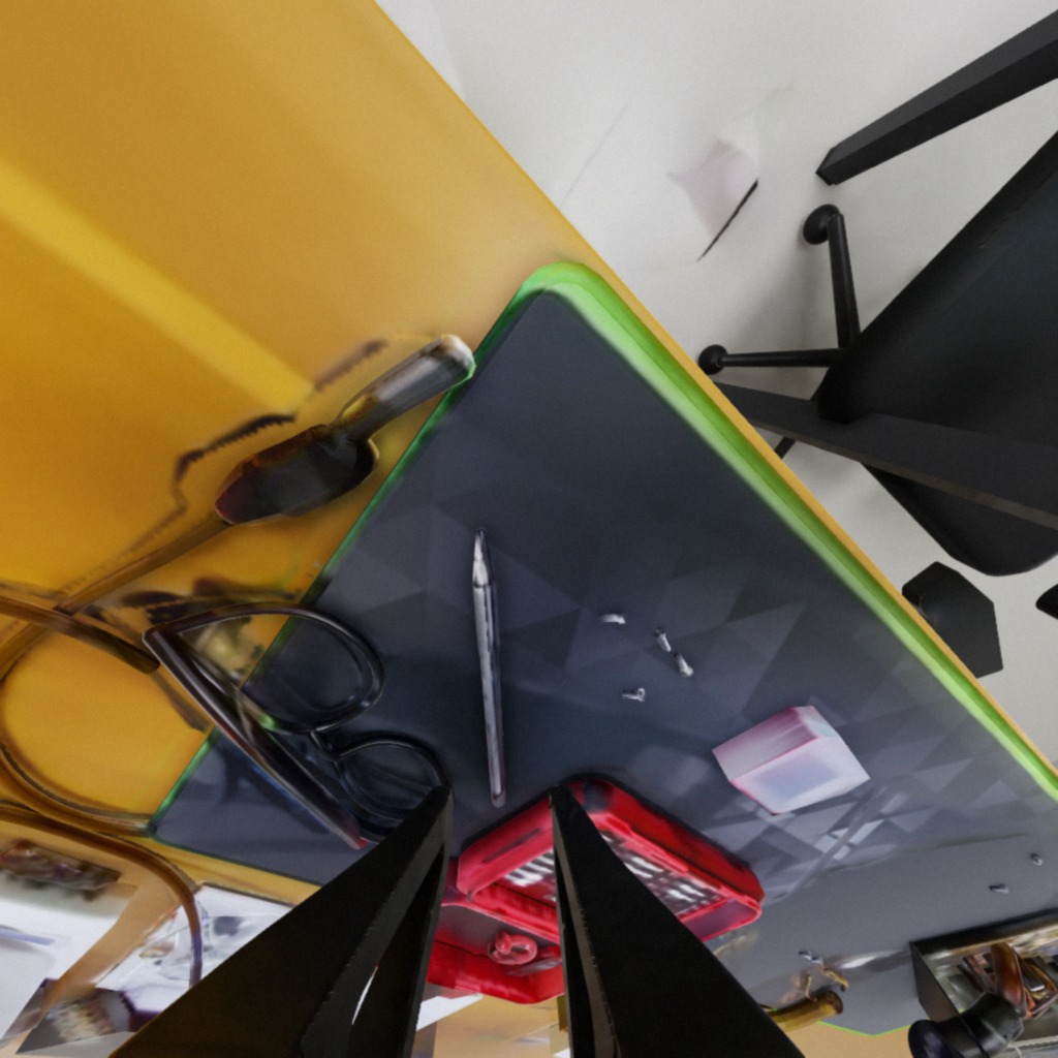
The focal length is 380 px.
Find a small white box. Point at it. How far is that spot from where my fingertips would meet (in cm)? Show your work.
Where the fingertips would meet: pixel (503, 802), depth ~ 10.7 cm
Small white box: pixel (798, 768), depth ~ 16.8 cm
Ahead = object depth - fingertip depth = 16.8 - 10.7 = 6.1 cm
Right of the fingertips ~ 12.8 cm
Down from the fingertips ~ 2.9 cm
Straight-line distance = sqrt(ahead**2 + right**2 + down**2) = sqrt(6.1**2 + 12.8**2 + 2.9**2) = 14.5 cm
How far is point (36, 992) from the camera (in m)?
0.23
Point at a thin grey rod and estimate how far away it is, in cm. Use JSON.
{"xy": [492, 698], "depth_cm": 15.3}
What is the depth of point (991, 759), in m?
0.20
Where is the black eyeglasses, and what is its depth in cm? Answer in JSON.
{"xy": [234, 722], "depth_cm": 12.7}
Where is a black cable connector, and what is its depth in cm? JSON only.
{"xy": [294, 478], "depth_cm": 9.9}
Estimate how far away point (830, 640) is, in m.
0.15
